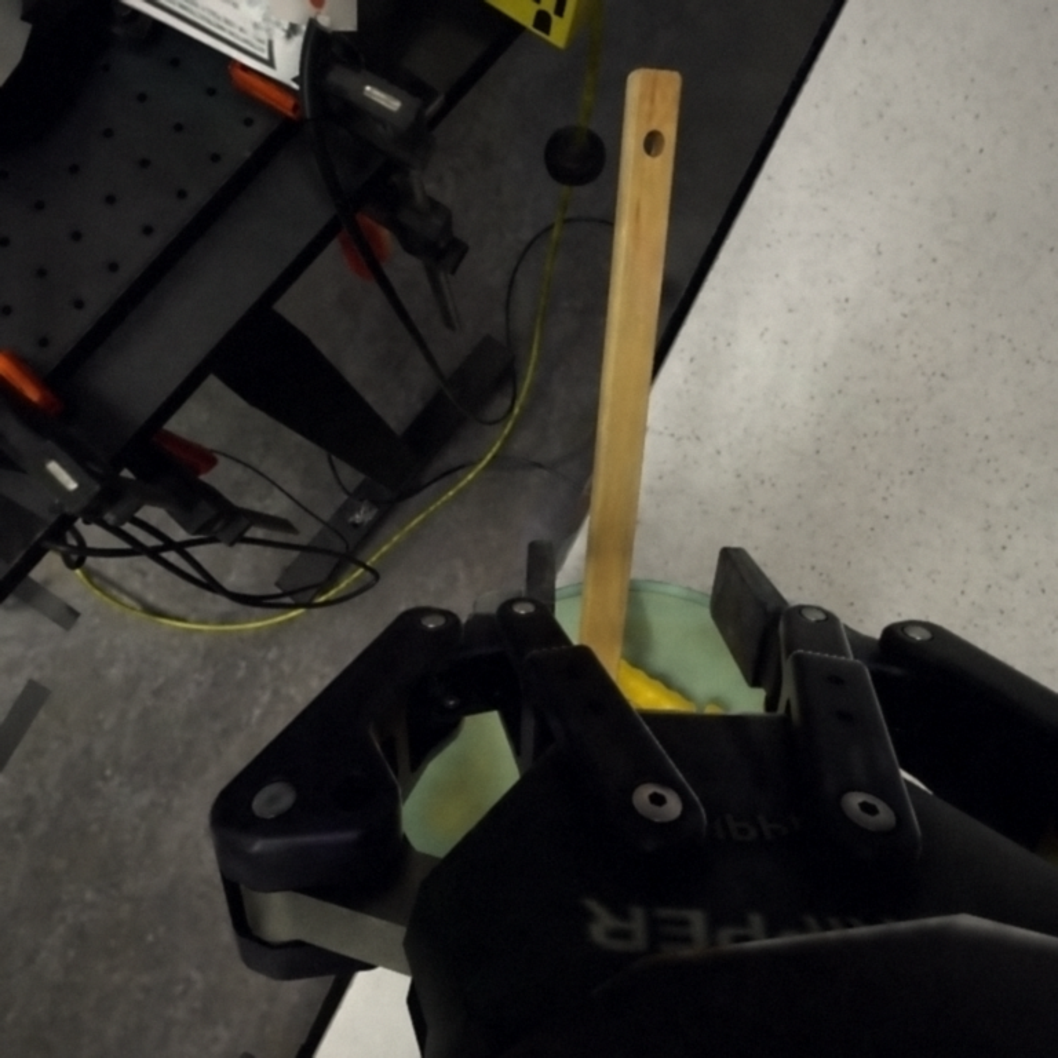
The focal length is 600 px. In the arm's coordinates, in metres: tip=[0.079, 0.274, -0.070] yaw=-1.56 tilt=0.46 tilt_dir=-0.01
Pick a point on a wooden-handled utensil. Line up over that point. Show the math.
Wooden-handled utensil: pixel (609, 604)
Spot straight below the gripper: (617, 570)
Error right in the image: about -0.002 m
Error up in the image: about -0.011 m
Image right, in the arm's axes = (cos(yaw), sin(yaw)) = (cos(-1.56), sin(-1.56)) = (0.011, -1.000)
Image up, in the arm's axes = (-sin(yaw), cos(yaw)) = (1.000, 0.011)
Move = error right * image right + error up * image up = -0.002 * (0.011, -1.000) + (-0.011) * (1.000, 0.011) = (-0.011, 0.002) m
Target = tip + move = (0.079, 0.274) + (-0.011, 0.002) = (0.068, 0.276) m
Length of the move = sqrt((-0.011)^2 + 0.002^2) = 0.011 m
Lined up already (within 0.02 m)? 0.011 < 0.02, so yes
